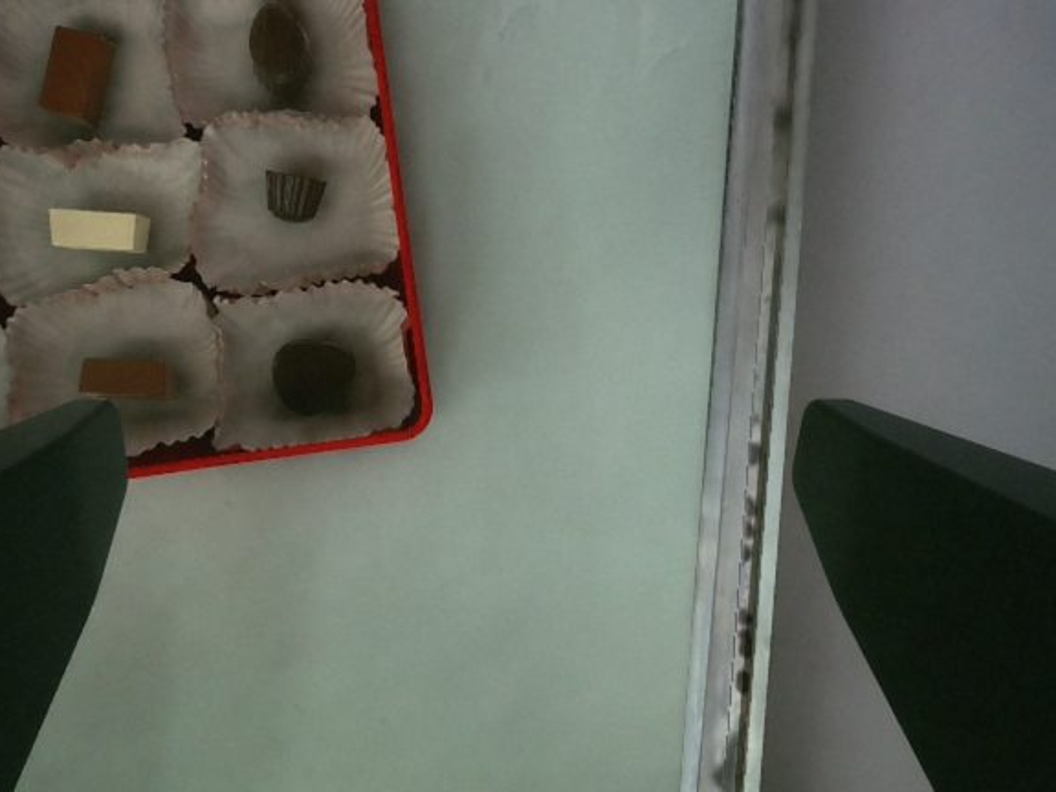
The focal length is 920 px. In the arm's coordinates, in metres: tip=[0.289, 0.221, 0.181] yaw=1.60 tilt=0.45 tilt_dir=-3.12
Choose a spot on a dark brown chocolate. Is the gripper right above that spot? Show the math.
Dark brown chocolate: at (286, 202)
Going straight down, the gripper lands at: (425, 413)
Offset right in the image ≈ -0.055 m
Offset up in the image ≈ 0.084 m
Image right, in the arm's axes = (cos(yaw), sin(yaw)) = (cos(1.60), sin(1.60)) = (-0.029, 1.000)
Image up, in the arm's axes = (-sin(yaw), cos(yaw)) = (-1.000, -0.029)
Move = offset right × image right + offset up × image up = -0.055 × (-0.029, 1.000) + 0.084 × (-1.000, -0.029) = (-0.082, -0.057) m
Target = tip + move = (0.289, 0.221) + (-0.082, -0.057) = (0.207, 0.164) m
Length of the move = √((-0.082)² + (-0.057)²) = 0.100 m
Lined up (within 0.02 m)? 0.100 ≥ 0.02, so no
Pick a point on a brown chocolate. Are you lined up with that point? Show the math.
Brown chocolate: at (98, 373)
Going straight down, the gripper lands at: (425, 413)
Offset right in the image ≈ -0.130 m
Offset up in the image ≈ 0.016 m
Image right, in the arm's axes = (cos(yaw), sin(yaw)) = (cos(1.60), sin(1.60)) = (-0.029, 1.000)
Image up, in the arm's axes = (-sin(yaw), cos(yaw)) = (-1.000, -0.029)
Move = offset right × image right + offset up × image up = -0.130 × (-0.029, 1.000) + 0.016 × (-1.000, -0.029) = (-0.012, -0.130) m
Target = tip + move = (0.289, 0.221) + (-0.012, -0.130) = (0.277, 0.091) m
Length of the move = √((-0.012)² + (-0.130)²) = 0.131 m
Lined up (within 0.02 m)? 0.131 ≥ 0.02, so no
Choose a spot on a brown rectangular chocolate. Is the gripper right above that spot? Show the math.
Brown rectangular chocolate: at (70, 81)
Going straight down, the gripper lands at: (425, 413)
Offset right in the image ≈ -0.142 m
Offset up in the image ≈ 0.132 m
Image right, in the arm's axes = (cos(yaw), sin(yaw)) = (cos(1.60), sin(1.60)) = (-0.029, 1.000)
Image up, in the arm's axes = (-sin(yaw), cos(yaw)) = (-1.000, -0.029)
Move = offset right × image right + offset up × image up = -0.142 × (-0.029, 1.000) + 0.132 × (-1.000, -0.029) = (-0.128, -0.146) m
Target = tip + move = (0.289, 0.221) + (-0.128, -0.146) = (0.161, 0.075) m
Length of the move = √((-0.128)² + (-0.146)²) = 0.194 m
Lined up (within 0.02 m)? 0.194 ≥ 0.02, so no
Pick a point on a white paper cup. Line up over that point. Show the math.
White paper cup: at (134, 187)
Going straight down, the gripper lands at: (425, 413)
Offset right in the image ≈ -0.122 m
Offset up in the image ≈ 0.095 m
Image right, in the arm's axes = (cos(yaw), sin(yaw)) = (cos(1.60), sin(1.60)) = (-0.029, 1.000)
Image up, in the arm's axes = (-sin(yaw), cos(yaw)) = (-1.000, -0.029)
Move = offset right × image right + offset up × image up = -0.122 × (-0.029, 1.000) + 0.095 × (-1.000, -0.029) = (-0.091, -0.125) m
Target = tip + move = (0.289, 0.221) + (-0.091, -0.125) = (0.198, 0.096) m
Length of the move = √((-0.091)² + (-0.125)²) = 0.155 m
Lined up to begin with (within 0.02 m)? 0.155 ≥ 0.02, so no
